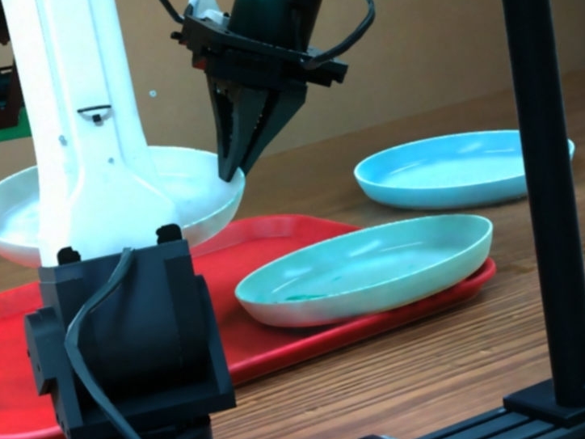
I'd like to know which is nearer the camera: the pale green plate seen at (x=394, y=269) or pixel (x=268, y=155). Answer: The pale green plate seen at (x=394, y=269).
How far into the scene is pixel (x=474, y=52), counting from the camera? Measure in m. Answer: 2.05 metres.
distance from camera to pixel (x=309, y=332)? Measure in m. Answer: 1.38 metres.
Which is further off, pixel (x=217, y=84) or pixel (x=332, y=38)? Answer: Pixel (x=332, y=38).
How far is pixel (x=383, y=175) from me, looking through this camera? Measure in m. Answer: 1.76 metres.
